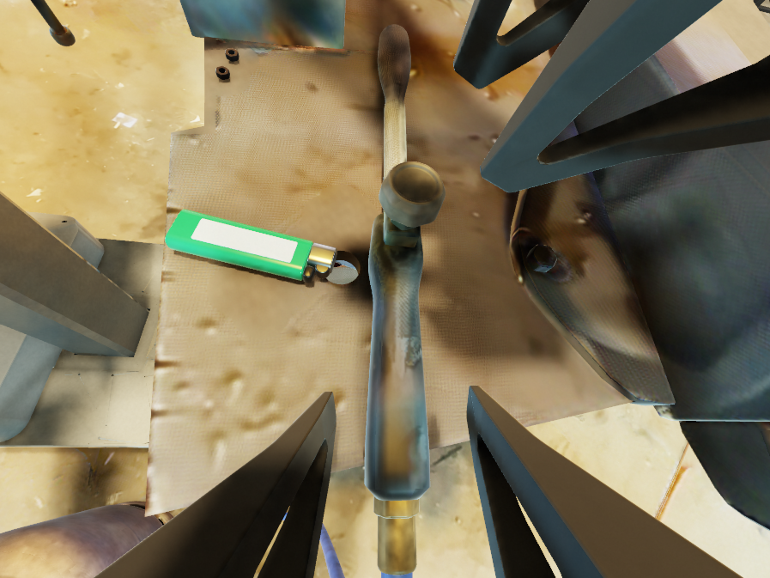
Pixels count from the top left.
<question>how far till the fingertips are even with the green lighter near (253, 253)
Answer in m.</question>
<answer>0.073 metres.</answer>
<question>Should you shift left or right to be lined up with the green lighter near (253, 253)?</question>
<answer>Left.</answer>
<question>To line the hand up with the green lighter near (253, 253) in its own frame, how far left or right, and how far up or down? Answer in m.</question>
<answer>Left: 0.073 metres / up: 0.027 metres.</answer>
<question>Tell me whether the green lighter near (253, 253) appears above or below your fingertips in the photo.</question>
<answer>Above.</answer>
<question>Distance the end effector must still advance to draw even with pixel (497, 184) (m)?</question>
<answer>0.021 metres.</answer>
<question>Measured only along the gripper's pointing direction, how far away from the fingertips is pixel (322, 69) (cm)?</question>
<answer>20.4 centimetres.</answer>
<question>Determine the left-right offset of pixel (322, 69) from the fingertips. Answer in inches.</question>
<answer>Left: 2.2 inches.</answer>
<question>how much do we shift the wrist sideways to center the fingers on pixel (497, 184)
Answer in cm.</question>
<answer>Right: 2.9 centimetres.</answer>
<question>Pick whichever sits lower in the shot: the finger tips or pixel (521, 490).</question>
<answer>Pixel (521, 490).</answer>
